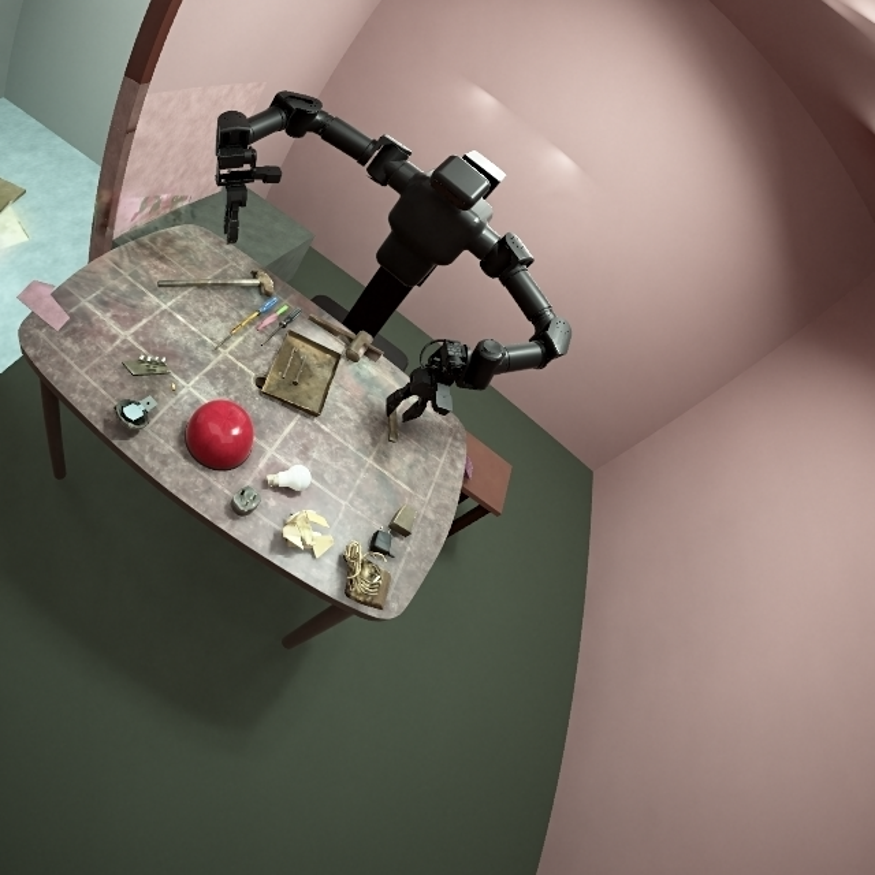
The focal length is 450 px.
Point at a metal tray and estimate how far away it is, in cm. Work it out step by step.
Pixel: (315, 364)
Edge pixels: (274, 360), (330, 385)
Size in pixels = sqrt((330 - 274)^2 + (385 - 360)^2) = 61 px
Actual size: about 16.7 cm
Depth = focal length * actual size / size in pixels = 450 * 16.7 / 61 = 123.2 cm
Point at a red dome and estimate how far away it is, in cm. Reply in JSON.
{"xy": [230, 432], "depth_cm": 86.3}
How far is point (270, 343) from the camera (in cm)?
115.0
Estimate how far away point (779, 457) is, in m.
1.857
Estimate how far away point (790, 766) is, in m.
0.929
